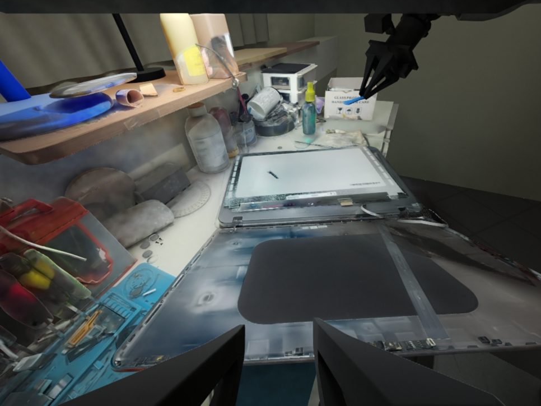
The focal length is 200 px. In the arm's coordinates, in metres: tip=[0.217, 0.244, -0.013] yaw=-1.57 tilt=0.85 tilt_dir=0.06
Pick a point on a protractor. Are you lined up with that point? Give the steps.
Protractor: pixel (177, 204)
Where the gripper would land, going straight down: (286, 361)
Error right in the image ≈ -0.243 m
Error up in the image ≈ 0.285 m
Image right, in the arm's axes = (cos(yaw), sin(yaw)) = (cos(-1.57), sin(-1.57)) = (0.001, -1.000)
Image up, in the arm's axes = (-sin(yaw), cos(yaw)) = (1.000, 0.001)
Move = error right * image right + error up * image up = -0.243 * (0.001, -1.000) + 0.285 * (1.000, 0.001) = (0.285, 0.243) m
Goal = tip + move = (0.217, 0.244) + (0.285, 0.243) = (0.502, 0.487) m
Length of the move = sqrt(0.285^2 + 0.243^2) = 0.375 m
Lined up (within 0.02 m)? 0.375 >= 0.02, so no
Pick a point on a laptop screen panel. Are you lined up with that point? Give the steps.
Laptop screen panel: pixel (353, 181)
Where the gripper would land, going straight down: (286, 361)
Error right in the image ≈ 0.137 m
Error up in the image ≈ 0.317 m
Image right, in the arm's axes = (cos(yaw), sin(yaw)) = (cos(-1.57), sin(-1.57)) = (0.001, -1.000)
Image up, in the arm's axes = (-sin(yaw), cos(yaw)) = (1.000, 0.001)
Move = error right * image right + error up * image up = 0.137 * (0.001, -1.000) + 0.317 * (1.000, 0.001) = (0.317, -0.137) m
Goal = tip + move = (0.217, 0.244) + (0.317, -0.137) = (0.534, 0.107) m
Length of the move = sqrt(0.317^2 + (-0.137)^2) = 0.345 m
Lined up (within 0.02 m)? 0.345 >= 0.02, so no
